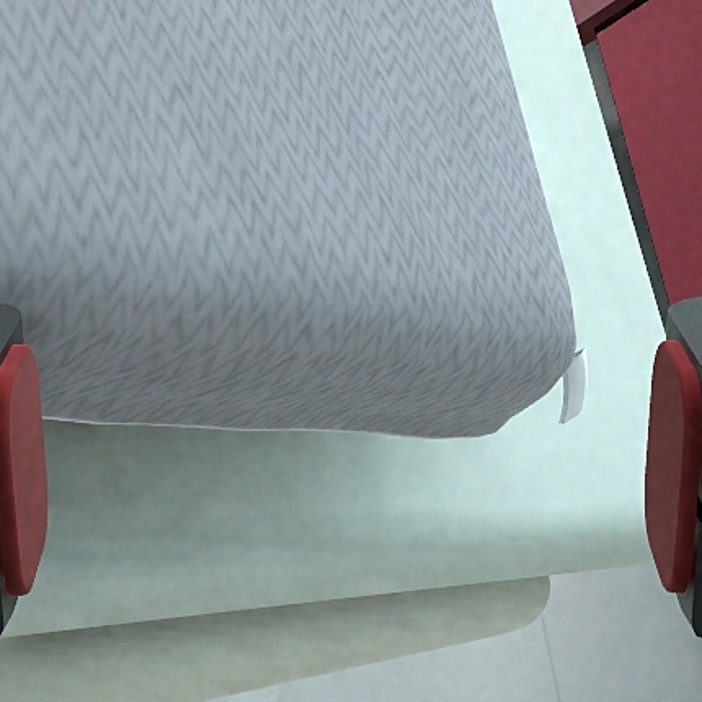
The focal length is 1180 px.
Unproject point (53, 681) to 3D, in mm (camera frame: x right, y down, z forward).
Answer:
(-88, 98, 351)

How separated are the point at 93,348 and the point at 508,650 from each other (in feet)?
3.987

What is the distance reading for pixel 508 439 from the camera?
449 millimetres

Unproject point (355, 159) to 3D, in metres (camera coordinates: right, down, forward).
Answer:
(0.001, -0.048, 0.294)

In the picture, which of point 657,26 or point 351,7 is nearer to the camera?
point 351,7

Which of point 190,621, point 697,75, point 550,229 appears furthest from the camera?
point 697,75

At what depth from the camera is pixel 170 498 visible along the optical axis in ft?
1.105

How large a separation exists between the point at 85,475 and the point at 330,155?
0.364 ft

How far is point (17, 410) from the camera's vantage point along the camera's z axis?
16.8cm

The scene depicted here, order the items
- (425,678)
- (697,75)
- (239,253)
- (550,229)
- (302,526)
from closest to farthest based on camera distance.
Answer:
(239,253) → (550,229) → (302,526) → (425,678) → (697,75)

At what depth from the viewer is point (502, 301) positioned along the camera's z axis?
314 millimetres

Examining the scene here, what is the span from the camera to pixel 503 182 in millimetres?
333

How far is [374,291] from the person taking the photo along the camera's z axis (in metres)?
0.283

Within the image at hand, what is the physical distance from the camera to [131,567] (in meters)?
0.324

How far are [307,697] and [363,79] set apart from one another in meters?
0.946

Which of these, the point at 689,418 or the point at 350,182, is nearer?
the point at 689,418

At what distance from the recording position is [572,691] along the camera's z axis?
1433 millimetres

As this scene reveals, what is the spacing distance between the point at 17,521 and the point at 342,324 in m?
0.124

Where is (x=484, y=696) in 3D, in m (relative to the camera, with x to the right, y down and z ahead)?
(0.148, 0.385, 1.327)

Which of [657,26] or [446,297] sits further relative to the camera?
[657,26]

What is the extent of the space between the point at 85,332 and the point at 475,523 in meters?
0.218

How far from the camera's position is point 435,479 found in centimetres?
41.4

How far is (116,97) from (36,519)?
4.15 inches
